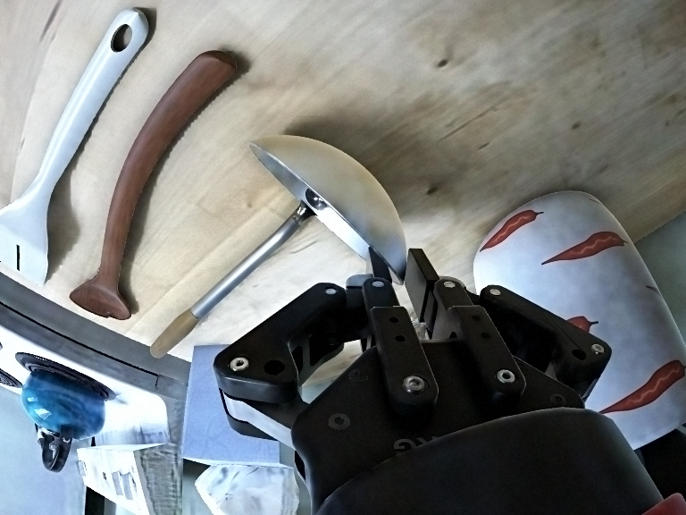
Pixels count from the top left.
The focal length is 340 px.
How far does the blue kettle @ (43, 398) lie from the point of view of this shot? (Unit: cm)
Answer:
Somewhere near 41.7 centimeters.
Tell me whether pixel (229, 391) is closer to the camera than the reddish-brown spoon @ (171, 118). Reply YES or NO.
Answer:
YES.
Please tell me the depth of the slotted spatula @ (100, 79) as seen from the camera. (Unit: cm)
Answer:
Depth: 12.5 centimeters.
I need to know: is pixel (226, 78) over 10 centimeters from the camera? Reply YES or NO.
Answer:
YES.
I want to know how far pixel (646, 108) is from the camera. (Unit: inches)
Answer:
5.9 inches or so.
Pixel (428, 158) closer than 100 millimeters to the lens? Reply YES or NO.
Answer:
NO.
